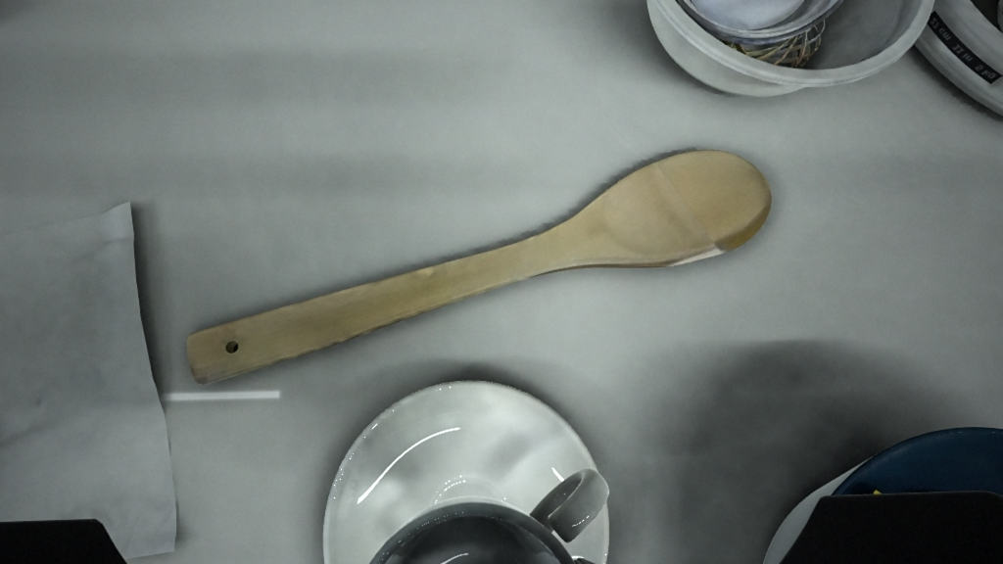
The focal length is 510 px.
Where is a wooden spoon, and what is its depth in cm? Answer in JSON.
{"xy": [686, 216], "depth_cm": 26.8}
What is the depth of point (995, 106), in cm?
29.2
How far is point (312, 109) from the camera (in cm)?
27.6
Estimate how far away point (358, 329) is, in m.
0.242
